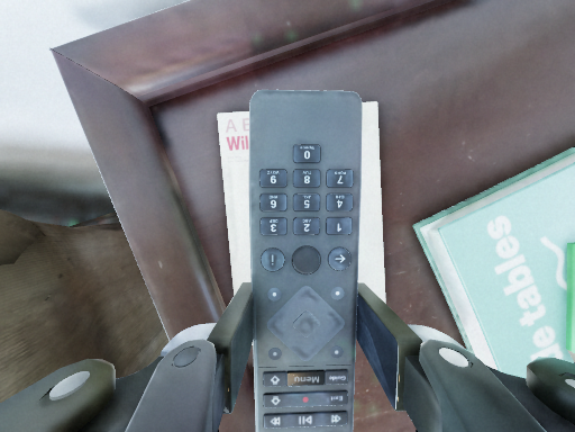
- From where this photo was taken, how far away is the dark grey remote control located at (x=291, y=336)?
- 6.9 centimeters
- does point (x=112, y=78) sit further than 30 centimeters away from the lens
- No
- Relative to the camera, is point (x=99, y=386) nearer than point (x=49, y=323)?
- Yes
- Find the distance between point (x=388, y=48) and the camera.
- 13.4 centimeters
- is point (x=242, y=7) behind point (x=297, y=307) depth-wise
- Yes
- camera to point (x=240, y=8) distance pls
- 10.7 centimeters
